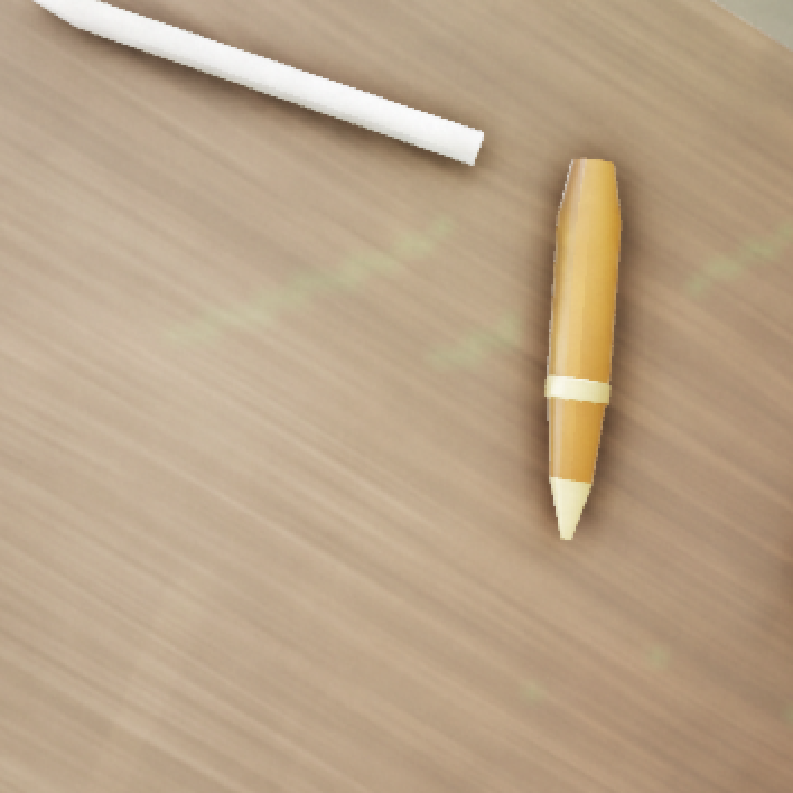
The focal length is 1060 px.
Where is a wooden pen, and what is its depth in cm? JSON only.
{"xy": [596, 274], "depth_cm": 28.4}
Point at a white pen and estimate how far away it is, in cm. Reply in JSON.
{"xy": [171, 43], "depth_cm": 28.5}
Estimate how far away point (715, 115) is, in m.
0.290
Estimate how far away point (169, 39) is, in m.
0.284
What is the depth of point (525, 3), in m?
0.288
